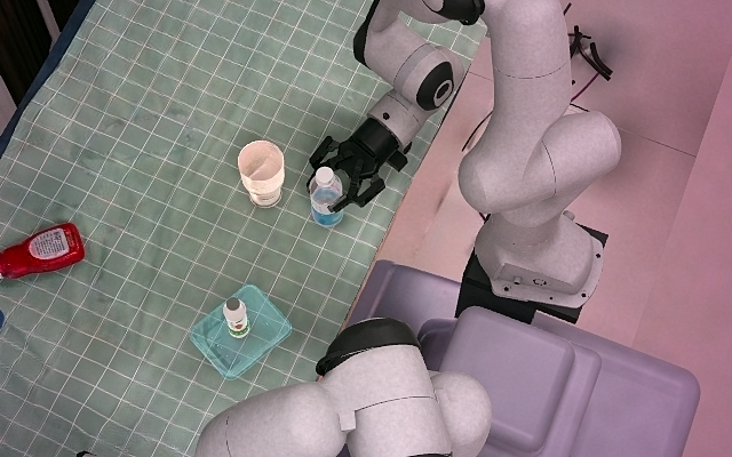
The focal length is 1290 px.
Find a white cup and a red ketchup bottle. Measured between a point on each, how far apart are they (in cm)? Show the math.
White cup: at (263, 166), depth ≈ 228.2 cm
Red ketchup bottle: at (69, 246), depth ≈ 222.2 cm
Difference across the image ≈ 36.0 cm
Depth difference = 228.2 - 222.2 = 6.0 cm
Straight-line distance = √(difference across the image² + depth difference²) = √(36.0² + 6.0²) = 36.5 cm
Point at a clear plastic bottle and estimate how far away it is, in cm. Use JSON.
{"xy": [320, 217], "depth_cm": 225.0}
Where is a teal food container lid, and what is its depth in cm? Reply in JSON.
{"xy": [207, 334], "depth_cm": 215.5}
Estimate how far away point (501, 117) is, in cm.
185.7
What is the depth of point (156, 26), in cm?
246.0
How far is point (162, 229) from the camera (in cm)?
228.7
